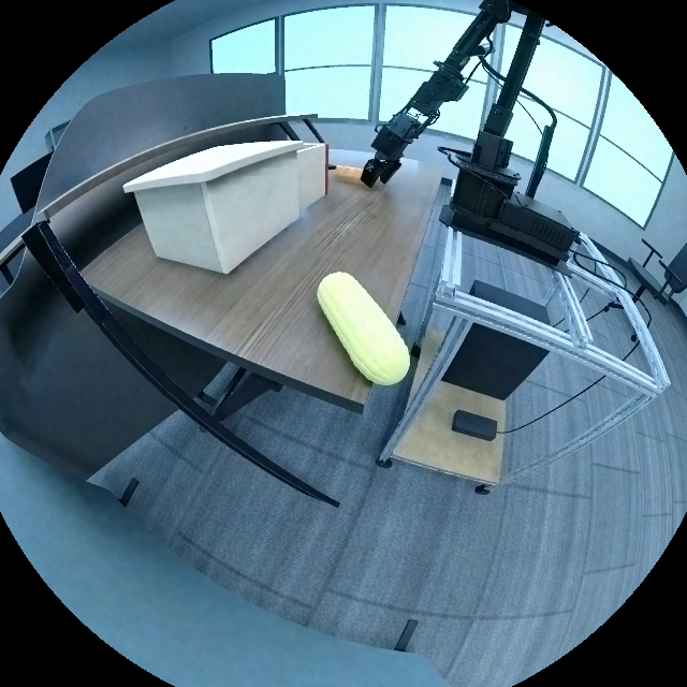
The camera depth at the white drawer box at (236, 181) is 18.9 centimetres.
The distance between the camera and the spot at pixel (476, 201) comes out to 29.3 centimetres.
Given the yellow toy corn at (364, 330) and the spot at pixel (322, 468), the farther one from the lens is the spot at pixel (322, 468).
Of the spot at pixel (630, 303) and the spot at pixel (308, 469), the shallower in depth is the spot at pixel (630, 303).
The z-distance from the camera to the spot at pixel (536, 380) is 100.7 centimetres.
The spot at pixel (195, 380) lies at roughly 84.3 centimetres from the camera.
